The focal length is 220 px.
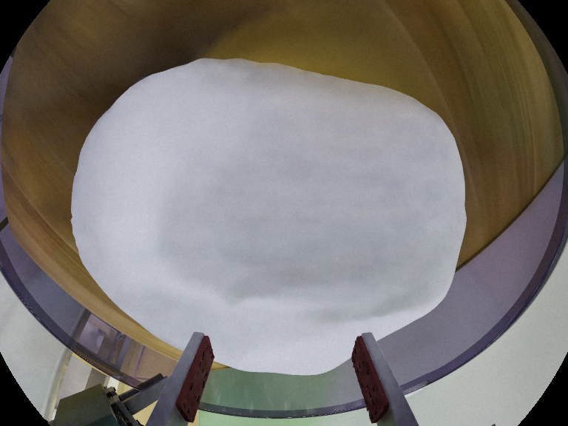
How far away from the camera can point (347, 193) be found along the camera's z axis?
0.05 meters

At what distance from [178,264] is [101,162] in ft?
0.20

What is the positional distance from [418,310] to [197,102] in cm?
14.2

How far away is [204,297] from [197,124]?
3.85 inches

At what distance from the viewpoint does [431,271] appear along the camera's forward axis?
6.2cm

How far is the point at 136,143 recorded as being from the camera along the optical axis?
6.7 centimetres

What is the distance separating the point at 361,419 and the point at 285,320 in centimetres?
30.5

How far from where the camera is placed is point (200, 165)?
0.06 meters

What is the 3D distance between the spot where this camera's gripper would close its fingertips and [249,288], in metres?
0.03

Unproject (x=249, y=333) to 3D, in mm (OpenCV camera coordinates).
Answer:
(-26, 90, 145)

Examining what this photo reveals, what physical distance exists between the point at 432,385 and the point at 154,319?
35.9cm

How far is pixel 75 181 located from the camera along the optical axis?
0.282 ft

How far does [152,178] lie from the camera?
0.07 m

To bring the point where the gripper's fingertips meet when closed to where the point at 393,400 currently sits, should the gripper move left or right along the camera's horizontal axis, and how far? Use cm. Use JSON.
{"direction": "right", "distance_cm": 3.8}

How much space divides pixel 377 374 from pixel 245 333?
11.0cm

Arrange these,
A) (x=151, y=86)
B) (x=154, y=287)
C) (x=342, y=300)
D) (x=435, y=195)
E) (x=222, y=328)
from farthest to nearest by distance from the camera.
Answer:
(x=222, y=328), (x=154, y=287), (x=342, y=300), (x=151, y=86), (x=435, y=195)

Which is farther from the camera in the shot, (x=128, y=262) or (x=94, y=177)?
(x=128, y=262)

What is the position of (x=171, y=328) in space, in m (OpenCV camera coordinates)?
(-0.086, 0.089, 0.135)

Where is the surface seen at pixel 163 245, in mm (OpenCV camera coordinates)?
(-52, 14, 82)

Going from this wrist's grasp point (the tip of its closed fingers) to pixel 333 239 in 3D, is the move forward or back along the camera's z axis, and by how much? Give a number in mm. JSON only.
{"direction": "back", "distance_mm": 32}

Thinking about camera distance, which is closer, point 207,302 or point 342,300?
point 342,300

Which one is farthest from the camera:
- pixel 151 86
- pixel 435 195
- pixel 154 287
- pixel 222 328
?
pixel 222 328

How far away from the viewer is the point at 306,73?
2.93 inches

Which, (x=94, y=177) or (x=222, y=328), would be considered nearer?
(x=94, y=177)

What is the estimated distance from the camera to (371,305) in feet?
0.29

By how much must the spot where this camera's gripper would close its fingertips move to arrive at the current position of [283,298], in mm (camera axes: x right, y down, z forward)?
(0, -25, 8)

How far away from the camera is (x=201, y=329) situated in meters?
0.14
